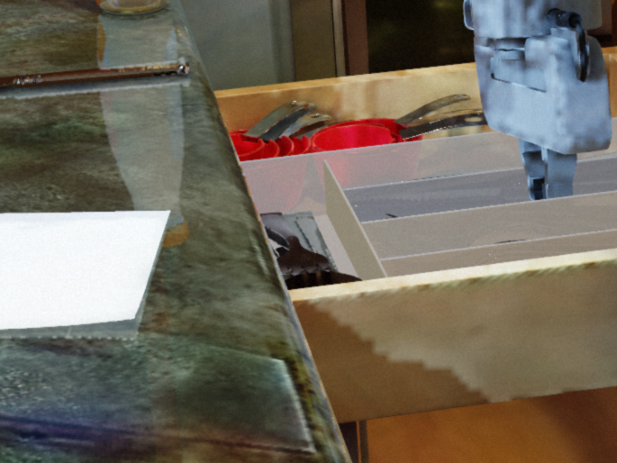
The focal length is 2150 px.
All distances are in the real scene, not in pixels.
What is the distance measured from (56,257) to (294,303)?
0.202 m

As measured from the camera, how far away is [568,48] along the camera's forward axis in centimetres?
139.6

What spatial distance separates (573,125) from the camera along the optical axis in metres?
1.392

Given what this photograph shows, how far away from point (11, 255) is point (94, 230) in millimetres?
51

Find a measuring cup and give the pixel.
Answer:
(421, 111)

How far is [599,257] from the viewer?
1.316m

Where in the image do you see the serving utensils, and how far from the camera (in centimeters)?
(276,223), 153.6 centimeters

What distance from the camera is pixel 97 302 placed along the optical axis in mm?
1071

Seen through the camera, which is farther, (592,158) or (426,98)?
(426,98)

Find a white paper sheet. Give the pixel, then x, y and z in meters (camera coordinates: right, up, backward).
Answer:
(26, 260), at (-0.149, -0.015, -1.132)

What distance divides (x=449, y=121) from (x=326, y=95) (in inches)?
4.45

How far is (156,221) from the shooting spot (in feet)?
3.855

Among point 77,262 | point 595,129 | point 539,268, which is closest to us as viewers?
point 77,262

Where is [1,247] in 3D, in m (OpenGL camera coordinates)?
(-0.165, -0.008, -1.153)

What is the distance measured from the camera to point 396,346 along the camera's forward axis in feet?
4.299

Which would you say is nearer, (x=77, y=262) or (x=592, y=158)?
(x=77, y=262)

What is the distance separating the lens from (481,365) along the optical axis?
132.3 cm

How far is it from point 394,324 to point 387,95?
431mm

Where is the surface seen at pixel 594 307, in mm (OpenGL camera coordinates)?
(176, -47, -1321)

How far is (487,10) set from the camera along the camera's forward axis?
1.455 metres
